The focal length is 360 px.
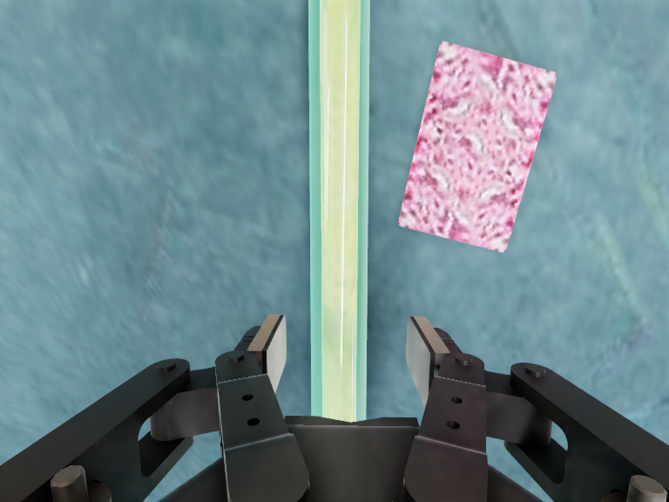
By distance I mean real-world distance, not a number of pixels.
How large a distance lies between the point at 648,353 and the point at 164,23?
0.30 metres

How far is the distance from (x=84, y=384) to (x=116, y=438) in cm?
15.4

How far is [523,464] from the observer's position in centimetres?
9.7

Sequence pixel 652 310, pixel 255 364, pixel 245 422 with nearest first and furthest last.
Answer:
pixel 245 422
pixel 255 364
pixel 652 310

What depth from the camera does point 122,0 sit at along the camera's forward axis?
0.16 meters

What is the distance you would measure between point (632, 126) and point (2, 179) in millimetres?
310

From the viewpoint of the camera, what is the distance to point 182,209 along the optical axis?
18.0 cm

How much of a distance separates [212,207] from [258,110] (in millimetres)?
53

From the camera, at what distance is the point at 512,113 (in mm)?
169

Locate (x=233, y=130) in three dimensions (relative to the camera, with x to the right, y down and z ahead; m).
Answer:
(-0.049, -0.058, 0.173)

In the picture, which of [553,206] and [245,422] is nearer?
[245,422]

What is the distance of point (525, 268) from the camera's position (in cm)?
18.4

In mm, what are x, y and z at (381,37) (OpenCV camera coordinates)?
(22, -99, 165)

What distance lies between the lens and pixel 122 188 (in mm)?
178

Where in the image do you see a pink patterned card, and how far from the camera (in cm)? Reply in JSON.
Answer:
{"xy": [480, 151], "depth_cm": 17.2}

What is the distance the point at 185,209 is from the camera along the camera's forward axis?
0.590 ft

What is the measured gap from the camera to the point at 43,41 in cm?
16.7

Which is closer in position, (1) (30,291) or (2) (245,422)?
(2) (245,422)
